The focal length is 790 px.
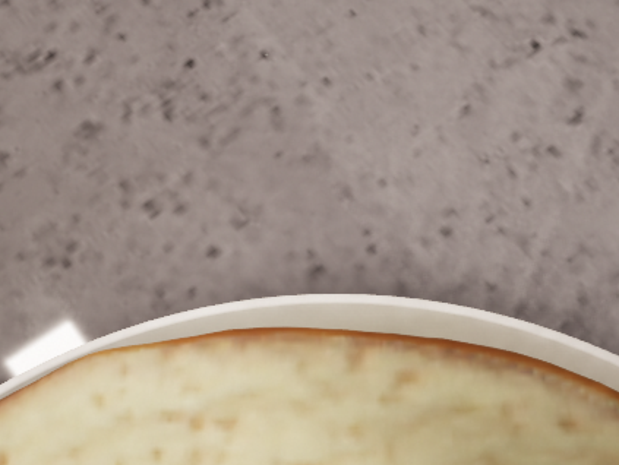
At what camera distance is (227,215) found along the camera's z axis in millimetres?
143

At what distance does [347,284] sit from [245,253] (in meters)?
0.02

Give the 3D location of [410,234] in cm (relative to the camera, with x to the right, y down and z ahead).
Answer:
(1.8, 0.0, 13.9)

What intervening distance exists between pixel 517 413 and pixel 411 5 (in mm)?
94

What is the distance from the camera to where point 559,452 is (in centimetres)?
8.6

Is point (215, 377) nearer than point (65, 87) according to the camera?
Yes

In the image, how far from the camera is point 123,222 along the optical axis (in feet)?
0.47

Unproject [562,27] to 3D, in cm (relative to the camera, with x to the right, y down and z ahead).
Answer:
(4.8, -3.9, 15.1)

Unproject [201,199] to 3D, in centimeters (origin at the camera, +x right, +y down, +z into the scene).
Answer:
(-2.0, -0.6, 14.5)

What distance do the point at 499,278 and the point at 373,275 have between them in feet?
0.07

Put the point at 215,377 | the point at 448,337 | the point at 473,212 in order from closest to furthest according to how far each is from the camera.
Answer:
the point at 215,377 → the point at 448,337 → the point at 473,212

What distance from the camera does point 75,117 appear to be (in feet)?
0.50

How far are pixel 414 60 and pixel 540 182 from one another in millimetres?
34

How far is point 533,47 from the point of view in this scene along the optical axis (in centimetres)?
15.0

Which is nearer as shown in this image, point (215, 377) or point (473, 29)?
point (215, 377)

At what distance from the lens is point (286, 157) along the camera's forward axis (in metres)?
0.15

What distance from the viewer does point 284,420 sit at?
0.09 meters

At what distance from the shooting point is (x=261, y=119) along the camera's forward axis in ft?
0.49

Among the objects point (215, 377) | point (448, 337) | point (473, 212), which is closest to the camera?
point (215, 377)

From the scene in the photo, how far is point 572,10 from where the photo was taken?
152 millimetres

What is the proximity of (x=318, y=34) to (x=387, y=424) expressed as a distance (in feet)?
0.29

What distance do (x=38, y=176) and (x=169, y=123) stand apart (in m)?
0.03

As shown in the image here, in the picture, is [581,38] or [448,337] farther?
[581,38]
